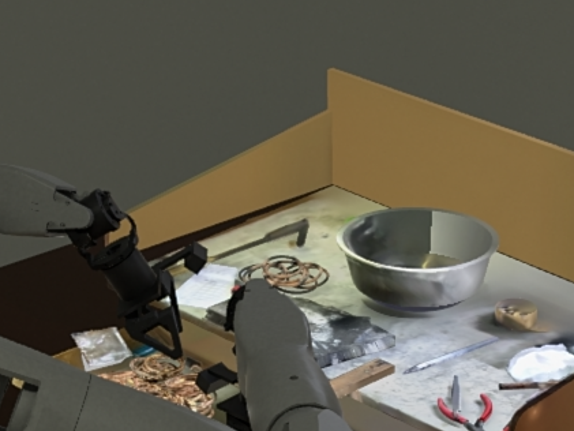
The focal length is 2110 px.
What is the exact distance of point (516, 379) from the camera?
2862 mm

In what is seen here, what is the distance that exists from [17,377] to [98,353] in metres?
0.923

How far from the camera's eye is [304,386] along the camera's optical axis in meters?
2.418

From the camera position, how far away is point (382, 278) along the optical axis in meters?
3.028

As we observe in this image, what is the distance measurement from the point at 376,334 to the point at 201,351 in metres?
0.333

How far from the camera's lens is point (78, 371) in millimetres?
2213

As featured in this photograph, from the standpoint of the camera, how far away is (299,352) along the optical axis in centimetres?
250.9

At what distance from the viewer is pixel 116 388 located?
7.264 feet

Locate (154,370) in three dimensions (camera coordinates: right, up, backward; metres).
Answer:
(-0.187, -0.218, -2.994)

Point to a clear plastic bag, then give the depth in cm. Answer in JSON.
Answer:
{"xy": [101, 341], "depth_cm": 311.2}

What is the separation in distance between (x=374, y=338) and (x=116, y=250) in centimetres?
38.7

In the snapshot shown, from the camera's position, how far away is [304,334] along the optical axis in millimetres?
2554

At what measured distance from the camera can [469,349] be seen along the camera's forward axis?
9.669 feet

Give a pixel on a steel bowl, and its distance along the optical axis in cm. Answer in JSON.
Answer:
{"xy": [427, 265], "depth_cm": 320.1}

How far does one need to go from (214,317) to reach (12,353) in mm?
875

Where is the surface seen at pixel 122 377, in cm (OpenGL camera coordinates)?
(-23.1, -22.6, -296.6)
